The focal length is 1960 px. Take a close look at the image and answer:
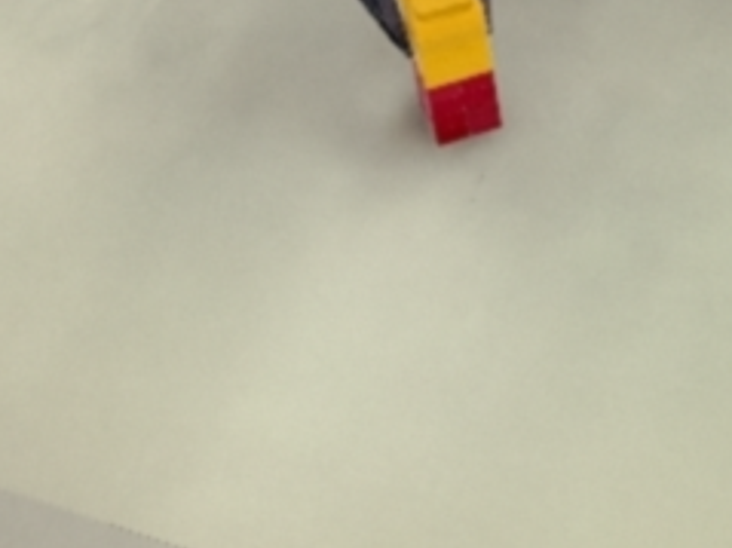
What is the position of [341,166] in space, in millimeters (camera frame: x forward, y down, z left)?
(918, -50, 11)

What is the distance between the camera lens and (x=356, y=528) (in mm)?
791

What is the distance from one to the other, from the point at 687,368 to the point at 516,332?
0.248 ft

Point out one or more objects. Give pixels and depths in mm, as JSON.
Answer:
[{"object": "red cube", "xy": [460, 114], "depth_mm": 903}, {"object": "yellow cube", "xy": [451, 1], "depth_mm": 857}]

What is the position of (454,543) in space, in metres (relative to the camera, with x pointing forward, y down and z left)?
(0.778, 0.106, -0.035)

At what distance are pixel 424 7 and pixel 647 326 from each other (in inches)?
6.71

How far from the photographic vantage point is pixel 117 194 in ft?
3.051

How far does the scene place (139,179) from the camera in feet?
3.065

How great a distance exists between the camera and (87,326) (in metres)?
0.881

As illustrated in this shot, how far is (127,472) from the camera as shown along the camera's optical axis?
826 millimetres

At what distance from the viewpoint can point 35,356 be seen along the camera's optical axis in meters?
0.875

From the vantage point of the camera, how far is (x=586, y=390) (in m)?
0.814

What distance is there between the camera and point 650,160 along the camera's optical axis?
2.917 feet

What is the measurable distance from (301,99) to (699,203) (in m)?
0.205
